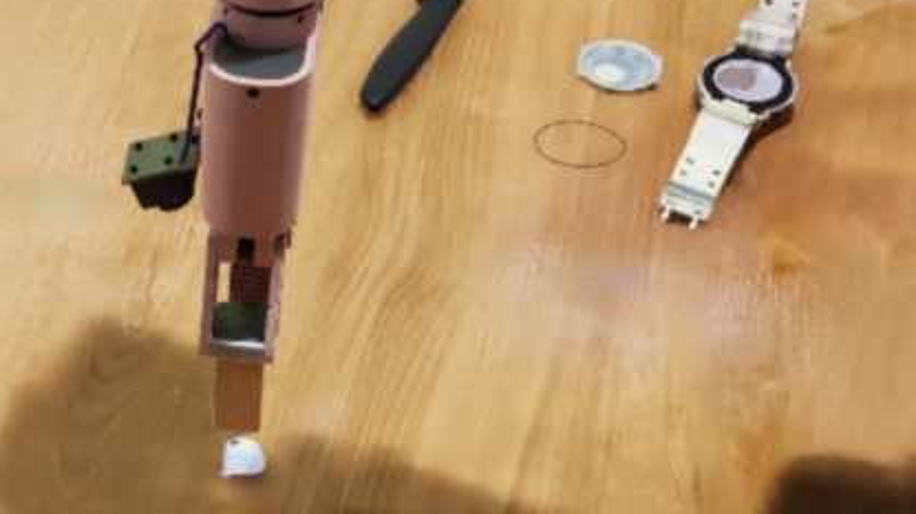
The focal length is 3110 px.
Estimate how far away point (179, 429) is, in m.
1.42
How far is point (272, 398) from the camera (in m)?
1.44
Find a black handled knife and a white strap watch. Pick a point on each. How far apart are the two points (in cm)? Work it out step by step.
Black handled knife: at (380, 87), depth: about 160.8 cm
White strap watch: at (740, 104), depth: about 159.6 cm
Offset in the image plane: about 18.4 cm
Depth offset = 160.8 - 159.6 = 1.2 cm
Straight-line distance = sqrt(offset in the image plane^2 + depth offset^2) = sqrt(18.4^2 + 1.2^2) = 18.4 cm
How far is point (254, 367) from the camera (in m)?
1.33
